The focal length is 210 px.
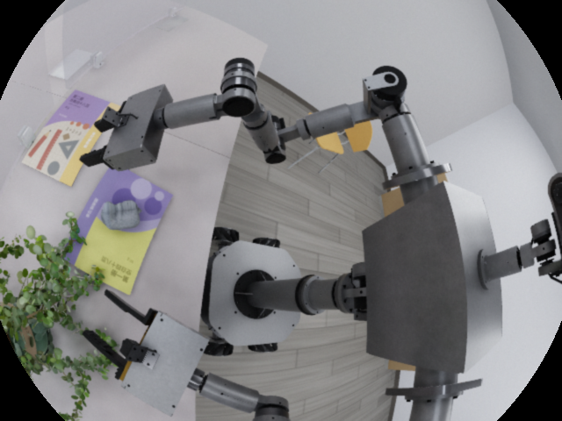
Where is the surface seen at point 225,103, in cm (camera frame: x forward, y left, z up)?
(25.6, 7.8, 15.0)

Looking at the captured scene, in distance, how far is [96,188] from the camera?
0.335 meters

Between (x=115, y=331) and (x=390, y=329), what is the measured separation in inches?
21.43

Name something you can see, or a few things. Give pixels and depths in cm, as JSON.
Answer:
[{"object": "chair", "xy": [364, 129], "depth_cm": 164.5}, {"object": "green potted plant", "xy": [54, 267], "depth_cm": 14.6}]

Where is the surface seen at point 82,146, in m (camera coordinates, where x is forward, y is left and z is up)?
(0.326, 0.483, 0.158)

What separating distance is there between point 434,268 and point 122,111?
1.871ft

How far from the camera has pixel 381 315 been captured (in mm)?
342

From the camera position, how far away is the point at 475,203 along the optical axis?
0.262 metres

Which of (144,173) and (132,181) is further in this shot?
(144,173)

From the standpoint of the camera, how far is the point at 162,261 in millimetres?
396

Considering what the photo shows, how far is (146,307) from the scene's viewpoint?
34.0 centimetres

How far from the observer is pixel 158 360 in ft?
0.641

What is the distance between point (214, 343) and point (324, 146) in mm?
1558

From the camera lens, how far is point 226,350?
0.877m

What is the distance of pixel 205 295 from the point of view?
0.955 m

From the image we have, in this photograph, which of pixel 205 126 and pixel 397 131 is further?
pixel 205 126

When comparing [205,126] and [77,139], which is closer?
[77,139]

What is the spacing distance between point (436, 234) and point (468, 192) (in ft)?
0.400
